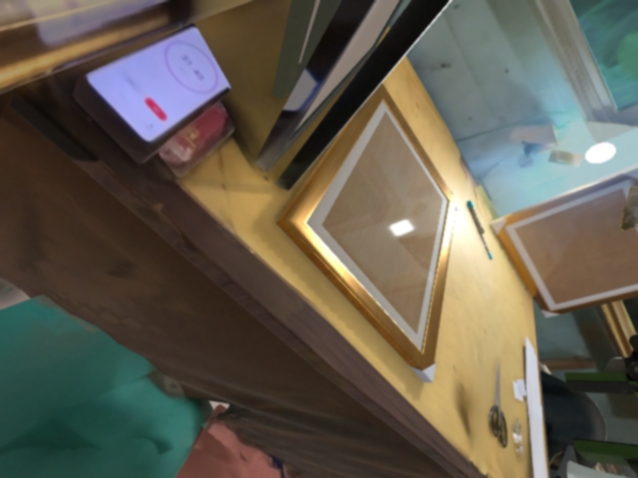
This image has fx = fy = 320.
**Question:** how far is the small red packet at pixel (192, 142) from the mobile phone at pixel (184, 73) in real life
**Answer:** 6.9 cm

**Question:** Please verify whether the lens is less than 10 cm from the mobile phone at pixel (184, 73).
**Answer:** no

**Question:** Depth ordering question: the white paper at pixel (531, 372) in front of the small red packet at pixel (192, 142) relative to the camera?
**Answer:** no

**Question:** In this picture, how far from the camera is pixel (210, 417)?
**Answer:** 102.1 cm

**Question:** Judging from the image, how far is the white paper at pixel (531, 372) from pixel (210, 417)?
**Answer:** 95.4 cm

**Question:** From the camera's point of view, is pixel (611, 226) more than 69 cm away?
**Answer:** yes

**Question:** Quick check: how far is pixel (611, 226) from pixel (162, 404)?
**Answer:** 132.2 cm

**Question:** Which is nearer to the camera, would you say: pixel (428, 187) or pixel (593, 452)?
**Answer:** pixel (593, 452)

